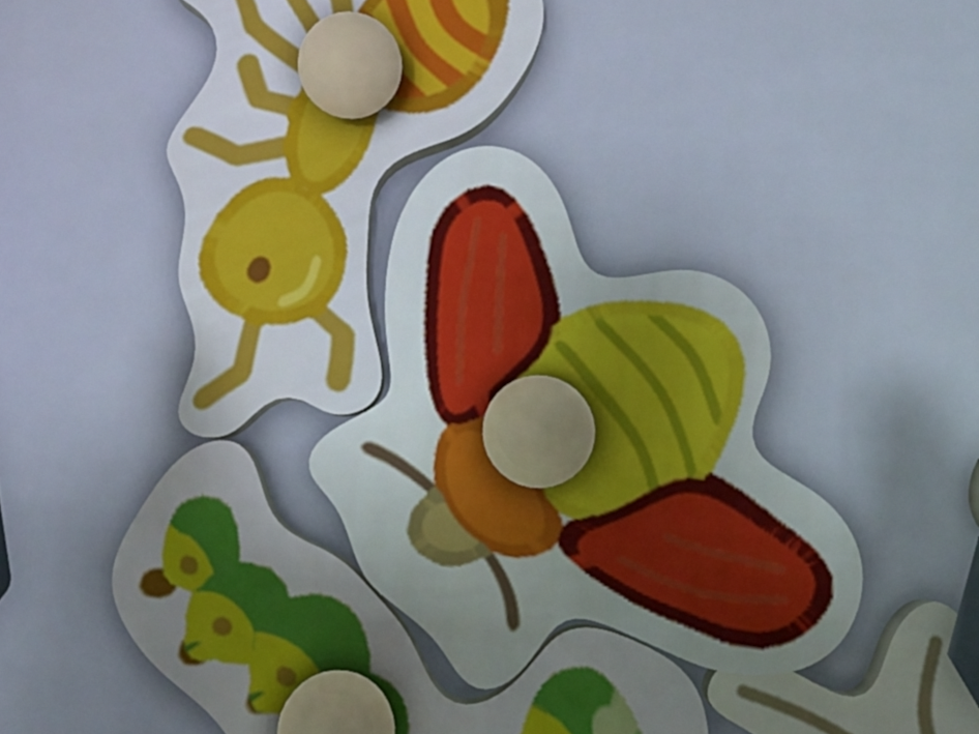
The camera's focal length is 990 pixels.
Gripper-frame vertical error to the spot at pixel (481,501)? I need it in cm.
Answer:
In the gripper's own frame, the vertical correction needed to align with the spot at pixel (481,501) is 1.9 centimeters down.
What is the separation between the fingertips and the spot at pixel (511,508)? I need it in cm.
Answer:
Something like 3.8 centimeters.
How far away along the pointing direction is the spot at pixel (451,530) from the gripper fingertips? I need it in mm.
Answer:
The spot at pixel (451,530) is 30 millimeters ahead.
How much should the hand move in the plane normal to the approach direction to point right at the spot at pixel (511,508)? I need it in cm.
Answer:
Move the gripper 0.3 centimeters right and 2.0 centimeters down.
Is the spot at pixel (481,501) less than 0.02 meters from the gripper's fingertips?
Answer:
no
